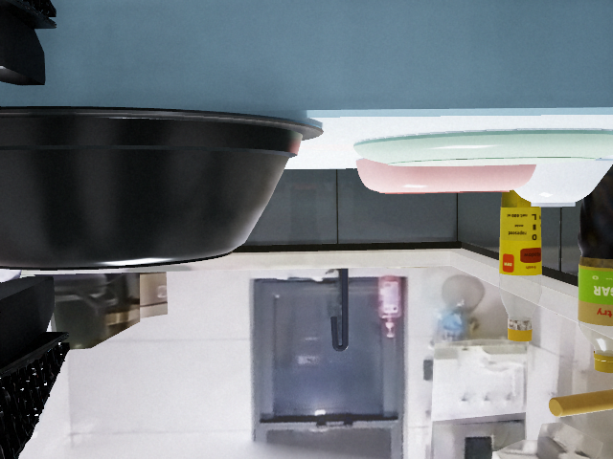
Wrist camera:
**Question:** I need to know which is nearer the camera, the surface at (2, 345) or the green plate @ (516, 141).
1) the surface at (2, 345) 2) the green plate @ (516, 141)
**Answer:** 1

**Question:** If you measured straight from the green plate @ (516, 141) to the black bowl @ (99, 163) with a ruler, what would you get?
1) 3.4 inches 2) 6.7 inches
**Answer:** 2

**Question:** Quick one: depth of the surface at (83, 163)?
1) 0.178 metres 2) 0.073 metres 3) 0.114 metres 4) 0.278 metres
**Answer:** 1

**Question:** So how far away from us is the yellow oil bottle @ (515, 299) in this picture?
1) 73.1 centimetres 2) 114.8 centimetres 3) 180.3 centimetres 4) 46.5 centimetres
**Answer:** 1

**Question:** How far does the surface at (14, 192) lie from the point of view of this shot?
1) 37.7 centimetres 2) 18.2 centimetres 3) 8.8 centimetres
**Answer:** 2

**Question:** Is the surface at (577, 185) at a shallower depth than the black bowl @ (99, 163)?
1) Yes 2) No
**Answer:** 2

